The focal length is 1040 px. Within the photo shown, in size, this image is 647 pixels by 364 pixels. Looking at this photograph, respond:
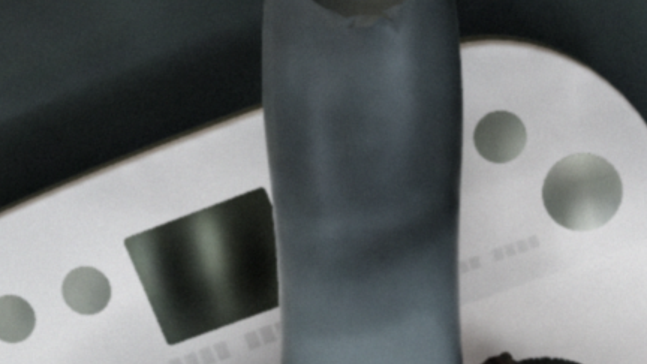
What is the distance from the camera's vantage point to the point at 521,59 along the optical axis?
0.169 metres

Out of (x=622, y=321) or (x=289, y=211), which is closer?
(x=289, y=211)

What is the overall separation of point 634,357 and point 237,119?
0.267 ft

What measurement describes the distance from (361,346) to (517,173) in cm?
6.0

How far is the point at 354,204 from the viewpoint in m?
0.112

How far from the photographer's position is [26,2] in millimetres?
188

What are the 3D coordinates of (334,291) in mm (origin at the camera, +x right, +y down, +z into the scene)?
(1, 13, 118)

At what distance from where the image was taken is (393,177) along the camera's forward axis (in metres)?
0.111

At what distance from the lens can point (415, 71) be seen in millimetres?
106

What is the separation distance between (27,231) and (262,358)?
4.6 centimetres

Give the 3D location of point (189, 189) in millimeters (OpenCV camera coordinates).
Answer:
(-23, 1, 178)

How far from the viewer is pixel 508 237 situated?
0.571 ft

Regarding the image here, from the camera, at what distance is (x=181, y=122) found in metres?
0.198

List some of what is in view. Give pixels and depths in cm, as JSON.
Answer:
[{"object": "white toy frying pan", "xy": [399, 186], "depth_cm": 11.1}]

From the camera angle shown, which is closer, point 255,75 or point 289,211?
point 289,211

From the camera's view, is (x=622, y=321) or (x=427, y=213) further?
(x=622, y=321)

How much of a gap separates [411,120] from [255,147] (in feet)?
0.231

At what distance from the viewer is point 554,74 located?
0.555ft
